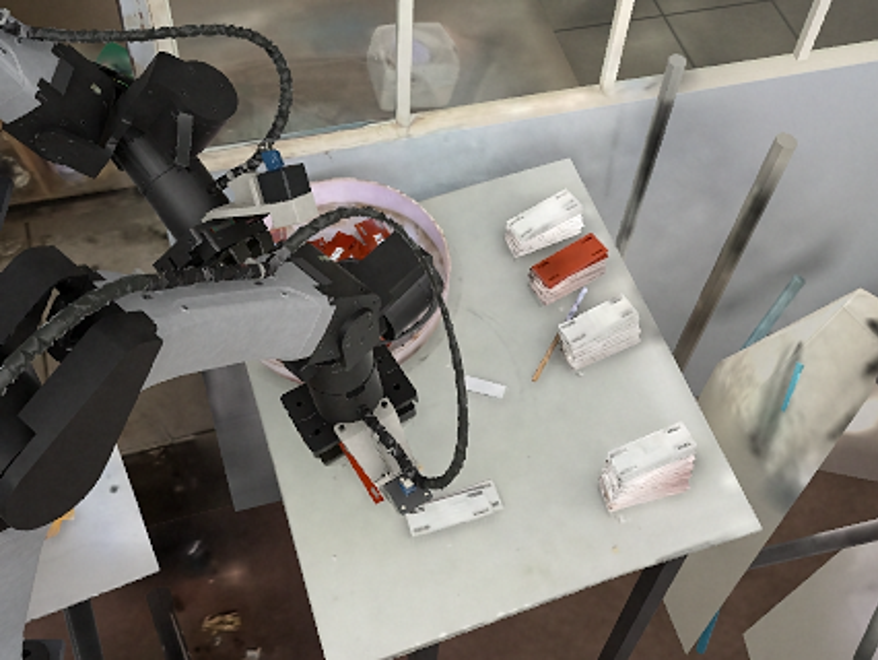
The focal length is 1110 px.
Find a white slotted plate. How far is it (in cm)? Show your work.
Pixel: (462, 508)
Endpoints: (408, 524), (490, 500)
Size in the image = √((490 − 408)² + (524 − 500)²) = 85 px
Physical size ≈ 7.6 cm
Distance from the camera = focal length × physical size ÷ size in the image = 1110 × 7.6 ÷ 85 = 99.2 cm
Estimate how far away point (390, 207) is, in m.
1.178
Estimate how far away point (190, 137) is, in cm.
89.2
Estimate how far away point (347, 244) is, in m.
1.142
